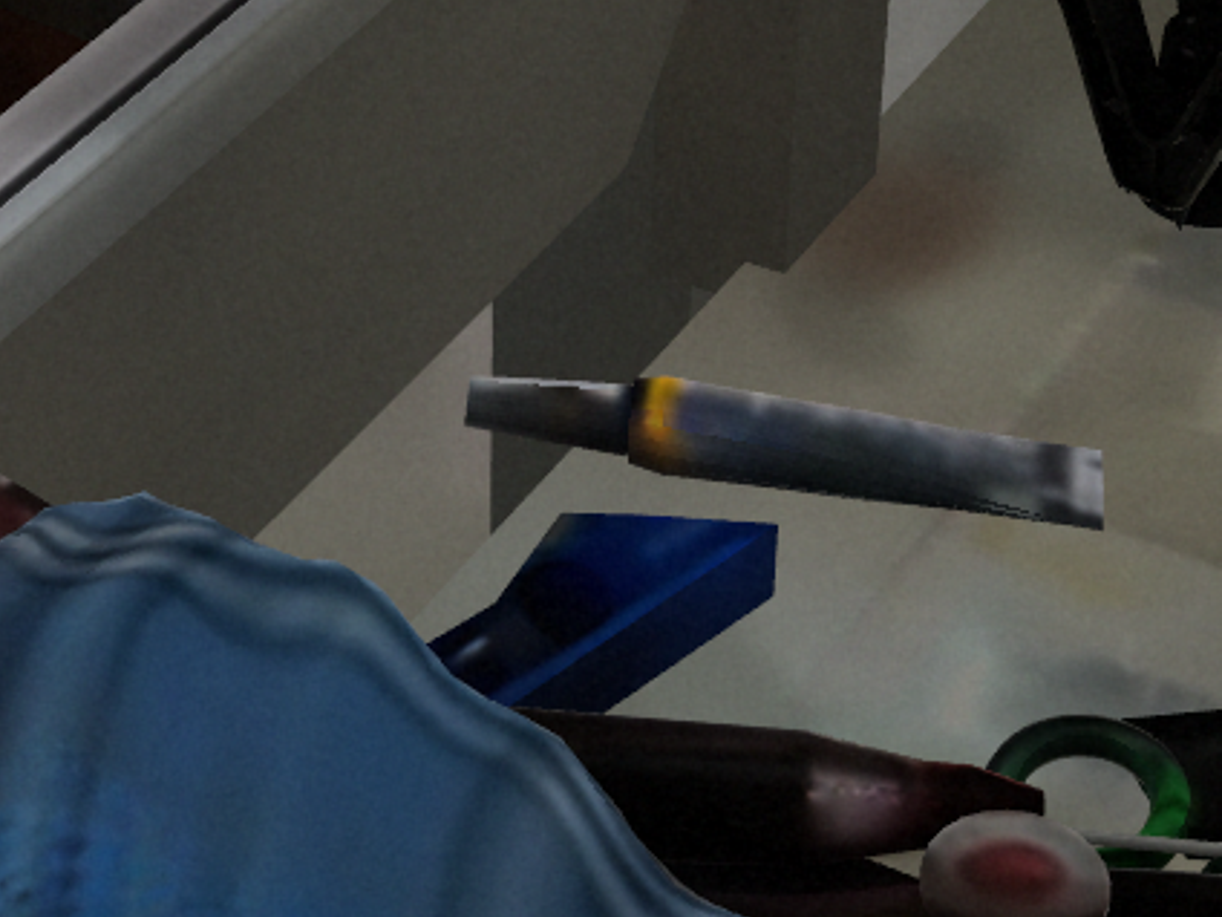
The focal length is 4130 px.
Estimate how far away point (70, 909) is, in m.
0.524
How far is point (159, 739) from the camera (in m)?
0.530
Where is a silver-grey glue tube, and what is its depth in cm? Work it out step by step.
Position in the image: (1004, 471)
Endpoints: (527, 406), (1103, 488)
Apparent span = √((1103 − 527)² + (488 − 406)²) = 582 px
Physical span ≈ 8.9 cm
Depth = focal length × physical span ÷ apparent span = 4130 × 8.9 ÷ 582 = 63.2 cm
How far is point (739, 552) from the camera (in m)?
0.617
